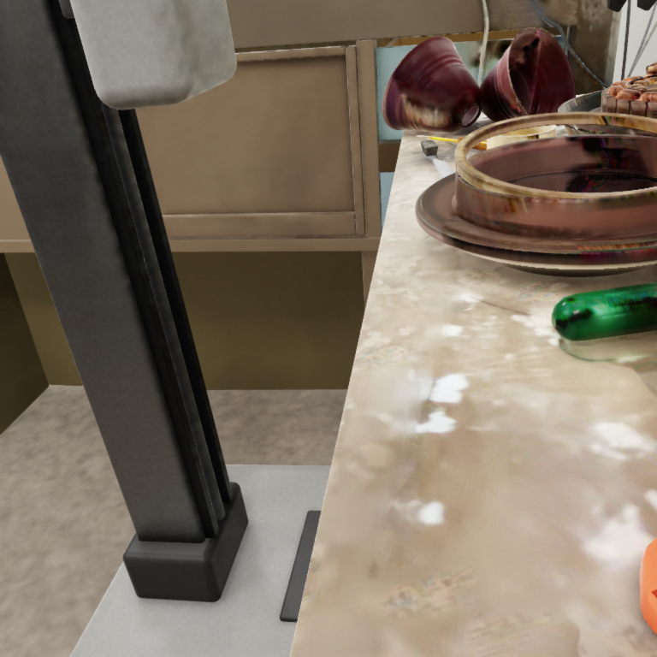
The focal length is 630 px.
the green screwdriver at (595, 321) camera range: 28.6 centimeters
the brown motor housing at (529, 195) / the green screwdriver at (595, 321) distance: 8.5 centimeters
3D distance between the grey toothbrush at (427, 149) and the surface at (583, 448): 45.3 centimeters
the maroon cup at (410, 101) → the surface at (204, 312) length: 104.7 centimeters
farthest of the maroon cup at (410, 101) and the surface at (204, 312): the surface at (204, 312)
